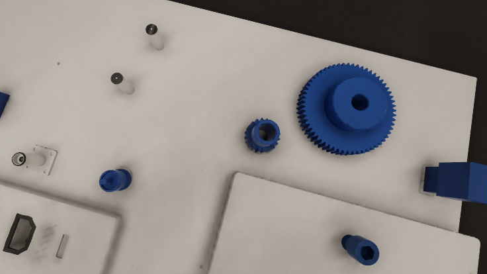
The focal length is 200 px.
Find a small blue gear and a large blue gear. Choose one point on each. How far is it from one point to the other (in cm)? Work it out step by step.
Small blue gear: at (267, 127), depth ≈ 13.1 cm
Large blue gear: at (349, 108), depth ≈ 12.4 cm
Difference in the image plane ≈ 4.9 cm
Depth difference = 13.1 - 12.4 = 0.7 cm
Straight-line distance = √(difference in the image plane² + depth difference²) = √(4.9² + 0.7²) = 4.9 cm
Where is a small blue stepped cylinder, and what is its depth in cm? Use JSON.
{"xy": [112, 178], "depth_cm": 12.5}
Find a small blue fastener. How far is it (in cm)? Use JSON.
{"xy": [364, 246], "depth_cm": 11.1}
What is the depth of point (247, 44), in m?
0.151
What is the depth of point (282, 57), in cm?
15.0
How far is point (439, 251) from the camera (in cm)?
12.0
